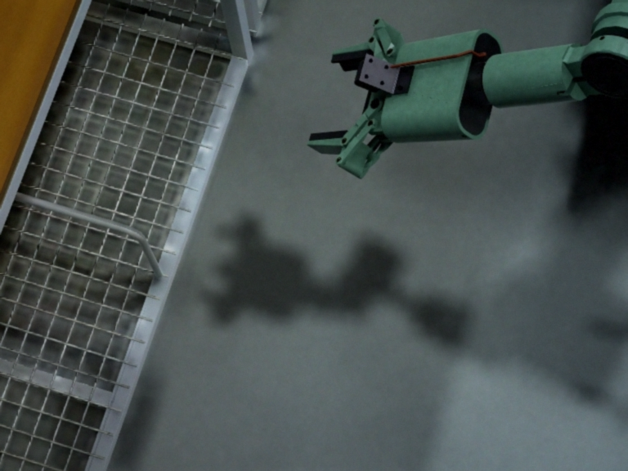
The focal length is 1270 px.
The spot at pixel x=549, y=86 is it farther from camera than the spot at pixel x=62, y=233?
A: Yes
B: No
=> B
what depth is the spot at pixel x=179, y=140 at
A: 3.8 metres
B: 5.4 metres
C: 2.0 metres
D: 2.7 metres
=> C
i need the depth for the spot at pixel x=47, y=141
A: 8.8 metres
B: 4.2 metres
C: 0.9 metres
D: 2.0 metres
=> D
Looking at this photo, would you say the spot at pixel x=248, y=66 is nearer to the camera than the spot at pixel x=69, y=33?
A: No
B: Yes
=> A
